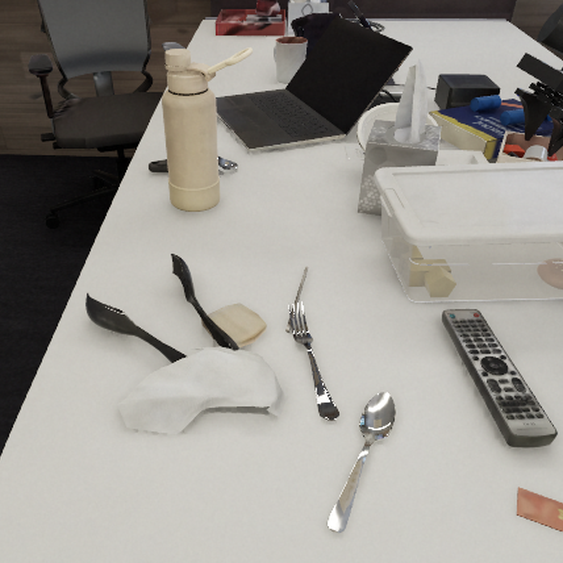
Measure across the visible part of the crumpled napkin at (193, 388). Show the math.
Physical size ≈ 17.2 cm
Edge pixels: (121, 401), (275, 375)
Apparent size = √((275 − 121)² + (401 − 375)²) = 156 px
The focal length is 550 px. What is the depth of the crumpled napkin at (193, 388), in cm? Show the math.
Distance from the camera = focal length × physical size / apparent size = 550 × 17.2 / 156 = 60.6 cm
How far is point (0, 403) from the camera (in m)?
1.60
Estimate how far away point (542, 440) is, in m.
0.55
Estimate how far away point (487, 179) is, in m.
0.80
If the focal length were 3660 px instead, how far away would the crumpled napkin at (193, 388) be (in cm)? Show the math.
Distance from the camera = focal length × physical size / apparent size = 3660 × 17.2 / 156 = 403.5 cm
